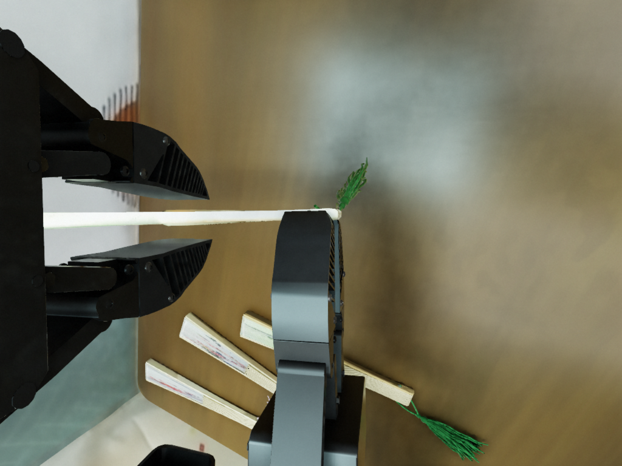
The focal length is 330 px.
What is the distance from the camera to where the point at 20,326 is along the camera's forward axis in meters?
0.068

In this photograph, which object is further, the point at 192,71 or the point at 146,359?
the point at 146,359

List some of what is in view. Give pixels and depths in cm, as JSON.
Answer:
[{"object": "white folding fan", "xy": [191, 323], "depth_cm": 43.9}, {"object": "green folding fan", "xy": [215, 216], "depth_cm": 18.7}]

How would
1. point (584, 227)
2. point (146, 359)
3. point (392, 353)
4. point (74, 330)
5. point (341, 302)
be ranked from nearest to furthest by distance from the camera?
point (74, 330) < point (341, 302) < point (584, 227) < point (392, 353) < point (146, 359)

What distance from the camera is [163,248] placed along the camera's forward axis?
14.8 cm

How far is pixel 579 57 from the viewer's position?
230 mm

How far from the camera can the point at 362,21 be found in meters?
0.272

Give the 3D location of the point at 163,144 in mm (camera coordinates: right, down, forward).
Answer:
(-62, -37, 139)

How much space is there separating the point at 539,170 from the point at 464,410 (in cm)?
24.7

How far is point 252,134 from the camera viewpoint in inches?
13.32

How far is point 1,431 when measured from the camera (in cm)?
35.9

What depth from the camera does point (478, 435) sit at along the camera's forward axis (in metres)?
0.345

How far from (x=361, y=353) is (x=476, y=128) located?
25.2 centimetres

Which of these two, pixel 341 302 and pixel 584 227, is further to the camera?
pixel 584 227

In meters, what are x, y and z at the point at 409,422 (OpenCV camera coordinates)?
(0.110, 0.212, 0.372)

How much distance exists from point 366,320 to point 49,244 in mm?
347

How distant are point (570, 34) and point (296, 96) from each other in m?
0.208

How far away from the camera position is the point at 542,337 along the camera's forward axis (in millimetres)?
293
